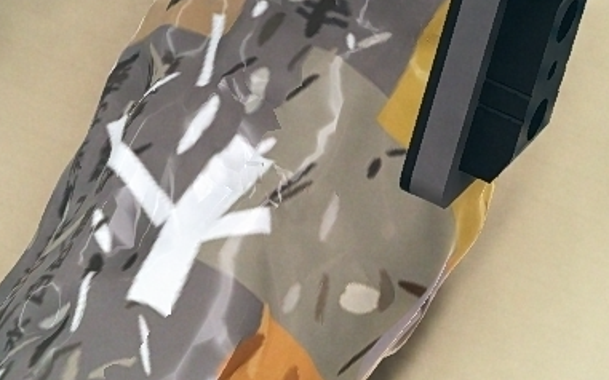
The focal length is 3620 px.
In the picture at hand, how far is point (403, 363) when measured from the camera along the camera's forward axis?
61.1 centimetres

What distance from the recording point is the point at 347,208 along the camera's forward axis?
22.20 inches

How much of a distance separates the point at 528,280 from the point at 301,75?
0.245 feet

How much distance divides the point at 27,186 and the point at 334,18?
0.262 ft

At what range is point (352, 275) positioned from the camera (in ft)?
1.849

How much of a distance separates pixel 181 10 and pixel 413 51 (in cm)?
3.8

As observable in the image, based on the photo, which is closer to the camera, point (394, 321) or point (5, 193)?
point (394, 321)

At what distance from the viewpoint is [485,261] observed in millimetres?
623

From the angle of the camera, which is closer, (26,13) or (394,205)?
(394,205)

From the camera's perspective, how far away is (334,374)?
0.563 metres

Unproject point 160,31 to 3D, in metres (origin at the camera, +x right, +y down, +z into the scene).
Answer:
(-0.023, -0.026, 0.581)

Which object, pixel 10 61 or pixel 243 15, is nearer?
pixel 243 15

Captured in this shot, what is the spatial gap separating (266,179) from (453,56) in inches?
2.85

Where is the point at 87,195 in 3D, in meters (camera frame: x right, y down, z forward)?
(-0.034, 0.001, 0.569)

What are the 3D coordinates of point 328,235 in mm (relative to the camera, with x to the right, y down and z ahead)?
(4, 7, 562)

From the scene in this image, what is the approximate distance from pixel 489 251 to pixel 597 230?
0.019m

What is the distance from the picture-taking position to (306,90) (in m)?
0.566

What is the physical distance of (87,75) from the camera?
2.107 feet

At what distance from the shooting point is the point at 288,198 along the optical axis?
21.96 inches

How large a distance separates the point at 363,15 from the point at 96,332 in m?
0.071

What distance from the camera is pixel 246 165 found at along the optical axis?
56.0 centimetres
